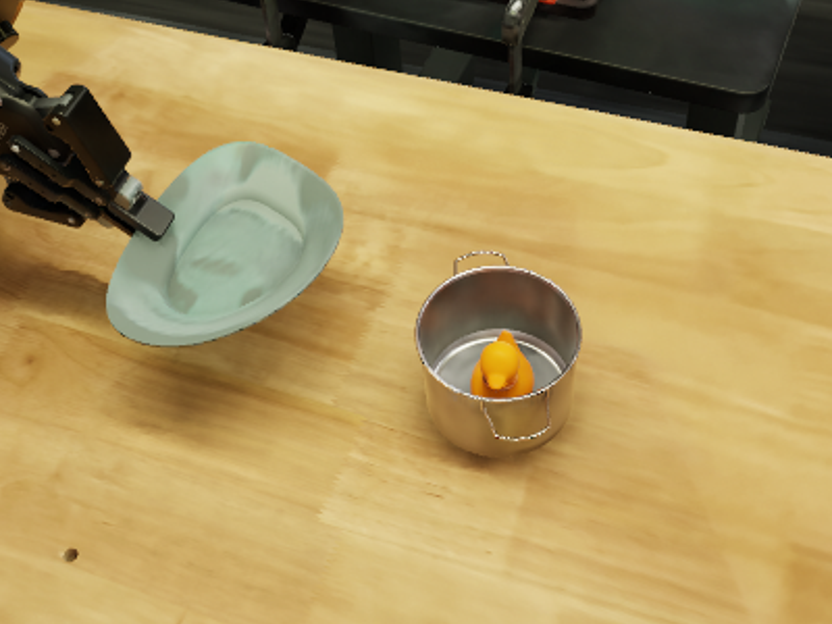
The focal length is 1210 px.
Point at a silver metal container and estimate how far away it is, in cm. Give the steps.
Position in the image: (504, 292)
Edge pixels: (480, 455), (508, 264)
Size in pixels = sqrt((508 - 480)**2 + (455 - 264)**2) = 193 px
Actual size ~ 11.5 cm
Distance from the camera = focal length * actual size / size in pixels = 1210 * 11.5 / 193 = 72.1 cm
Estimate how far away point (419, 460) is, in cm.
72.5
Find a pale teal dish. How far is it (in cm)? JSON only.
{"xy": [238, 217], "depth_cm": 77.7}
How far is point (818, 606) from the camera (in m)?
0.643
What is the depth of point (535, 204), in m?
0.846
